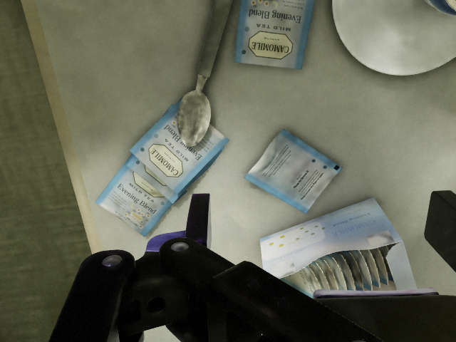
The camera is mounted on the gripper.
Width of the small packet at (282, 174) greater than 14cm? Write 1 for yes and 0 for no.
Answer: 0
